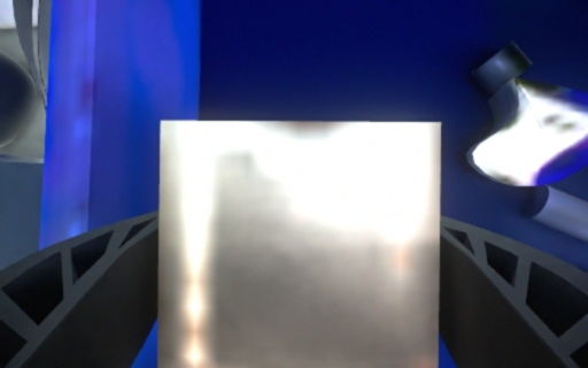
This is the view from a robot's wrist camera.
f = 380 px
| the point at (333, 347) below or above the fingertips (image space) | below |
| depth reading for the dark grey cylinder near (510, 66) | 0.251 m |
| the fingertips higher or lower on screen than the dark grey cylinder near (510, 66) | lower |
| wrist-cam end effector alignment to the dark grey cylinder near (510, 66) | 0.139 m to the right / 0.035 m up |
